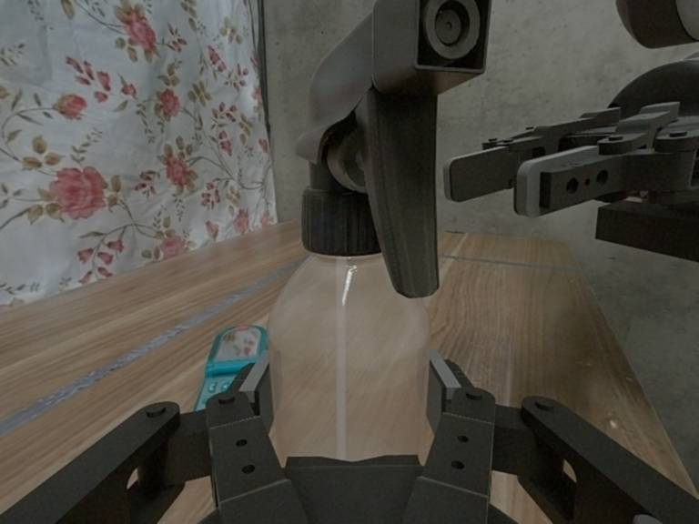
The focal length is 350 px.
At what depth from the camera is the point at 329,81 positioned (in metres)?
0.095

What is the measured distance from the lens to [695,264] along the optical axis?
720 millimetres

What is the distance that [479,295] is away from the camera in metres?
0.514

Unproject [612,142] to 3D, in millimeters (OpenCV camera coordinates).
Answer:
(104, -48, 139)

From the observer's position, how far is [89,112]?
0.568 m

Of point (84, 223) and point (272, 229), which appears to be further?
point (272, 229)

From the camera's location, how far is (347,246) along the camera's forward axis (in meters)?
0.105

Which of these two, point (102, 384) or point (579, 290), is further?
point (579, 290)

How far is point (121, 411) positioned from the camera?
29.0cm

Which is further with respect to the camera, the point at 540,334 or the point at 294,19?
the point at 294,19

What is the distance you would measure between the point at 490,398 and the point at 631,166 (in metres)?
0.109

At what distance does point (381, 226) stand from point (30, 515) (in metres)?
0.087

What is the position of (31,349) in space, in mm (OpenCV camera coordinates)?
(-346, 96, 381)

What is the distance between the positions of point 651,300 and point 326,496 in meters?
0.967

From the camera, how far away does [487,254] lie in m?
0.710

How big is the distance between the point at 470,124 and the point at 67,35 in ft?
2.531

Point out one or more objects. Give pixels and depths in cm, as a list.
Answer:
- black spray cap (368,161): 7.7 cm

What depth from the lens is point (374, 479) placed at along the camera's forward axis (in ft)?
0.244
